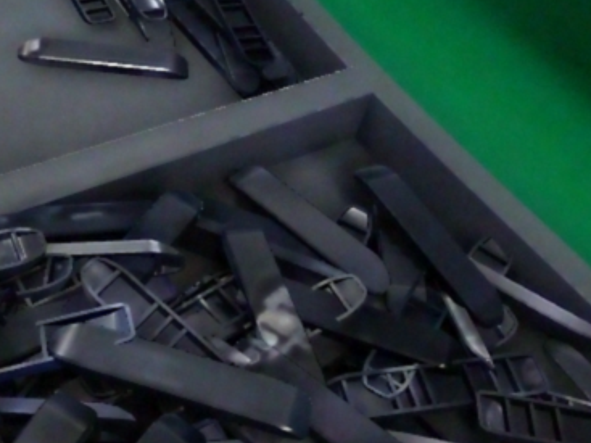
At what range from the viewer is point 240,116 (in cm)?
28.1

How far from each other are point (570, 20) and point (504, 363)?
23.7cm

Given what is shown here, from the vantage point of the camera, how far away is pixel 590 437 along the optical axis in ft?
0.775

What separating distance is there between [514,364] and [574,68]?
0.651 feet

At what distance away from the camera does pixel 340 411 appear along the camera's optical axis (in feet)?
0.712

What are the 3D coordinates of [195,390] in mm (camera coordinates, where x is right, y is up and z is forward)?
(-22, -36, 201)

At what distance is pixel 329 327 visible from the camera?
0.235 m

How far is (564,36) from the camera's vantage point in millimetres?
420

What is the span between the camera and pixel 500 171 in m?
0.347

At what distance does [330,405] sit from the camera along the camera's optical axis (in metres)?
0.218

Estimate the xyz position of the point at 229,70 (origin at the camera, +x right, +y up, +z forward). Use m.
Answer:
(-0.023, 0.052, 0.314)

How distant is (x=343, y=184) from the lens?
0.302 meters

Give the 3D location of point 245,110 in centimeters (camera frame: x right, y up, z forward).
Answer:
(-1.5, 3.4, 28.4)

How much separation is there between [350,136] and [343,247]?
0.209 feet

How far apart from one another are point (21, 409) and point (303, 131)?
5.37 inches

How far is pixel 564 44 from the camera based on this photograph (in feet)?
1.363
